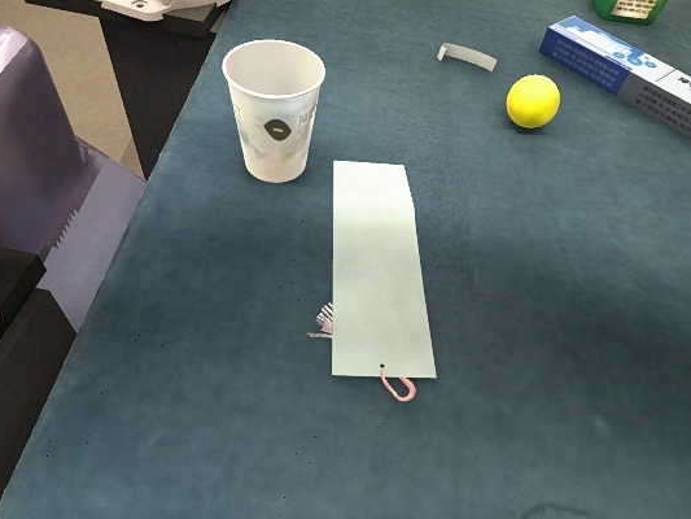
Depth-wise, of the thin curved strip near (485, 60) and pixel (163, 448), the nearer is pixel (163, 448).
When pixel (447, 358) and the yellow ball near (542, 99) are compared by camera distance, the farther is the yellow ball near (542, 99).
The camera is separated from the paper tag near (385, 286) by 14.8 inches.
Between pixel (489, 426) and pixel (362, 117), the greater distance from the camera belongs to pixel (362, 117).
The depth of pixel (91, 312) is 13.5 inches.
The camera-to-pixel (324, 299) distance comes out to 14.5 inches.
